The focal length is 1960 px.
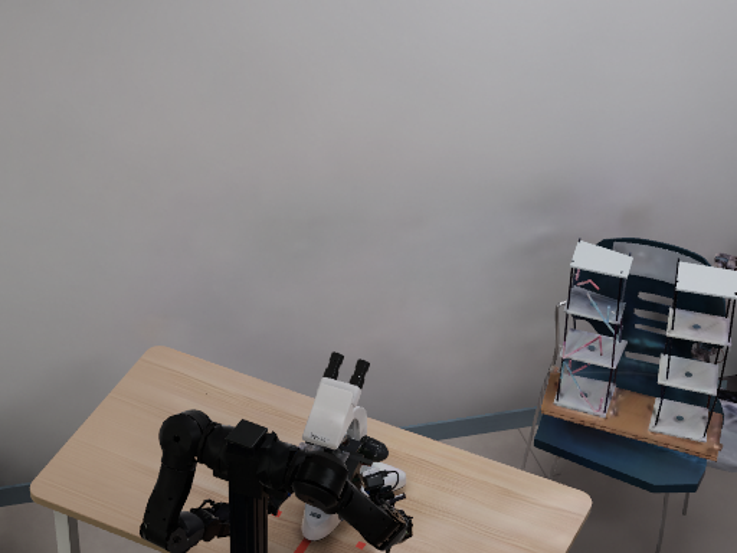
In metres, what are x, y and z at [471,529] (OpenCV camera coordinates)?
(0.238, 0.584, 4.539)

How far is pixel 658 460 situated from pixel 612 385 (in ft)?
0.901

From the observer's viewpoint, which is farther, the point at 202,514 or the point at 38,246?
the point at 38,246

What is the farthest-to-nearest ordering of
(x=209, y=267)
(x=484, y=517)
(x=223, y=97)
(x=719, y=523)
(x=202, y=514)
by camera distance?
1. (x=719, y=523)
2. (x=209, y=267)
3. (x=223, y=97)
4. (x=484, y=517)
5. (x=202, y=514)

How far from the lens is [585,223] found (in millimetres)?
5474

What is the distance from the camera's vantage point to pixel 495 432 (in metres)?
5.886

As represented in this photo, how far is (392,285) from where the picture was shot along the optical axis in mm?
5443

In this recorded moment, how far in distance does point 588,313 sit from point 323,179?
0.774m

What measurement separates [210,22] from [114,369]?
1.111 metres

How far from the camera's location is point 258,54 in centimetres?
486.5

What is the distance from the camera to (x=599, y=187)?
5.405 metres

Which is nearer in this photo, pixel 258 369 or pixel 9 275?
pixel 9 275

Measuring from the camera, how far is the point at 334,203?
17.111 ft

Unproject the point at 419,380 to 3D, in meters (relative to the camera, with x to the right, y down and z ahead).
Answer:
(0.148, 0.303, 5.695)

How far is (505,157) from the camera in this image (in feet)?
17.254

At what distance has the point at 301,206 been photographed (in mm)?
5194

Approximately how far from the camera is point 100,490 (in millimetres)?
4604

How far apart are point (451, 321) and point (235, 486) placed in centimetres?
165.8

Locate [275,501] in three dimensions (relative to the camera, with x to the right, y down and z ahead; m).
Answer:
(-0.207, 0.503, 4.390)

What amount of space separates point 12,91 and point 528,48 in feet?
4.320

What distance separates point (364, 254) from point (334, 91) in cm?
54.9

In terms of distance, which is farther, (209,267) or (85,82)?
(209,267)

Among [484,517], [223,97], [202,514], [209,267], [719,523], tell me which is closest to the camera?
[202,514]
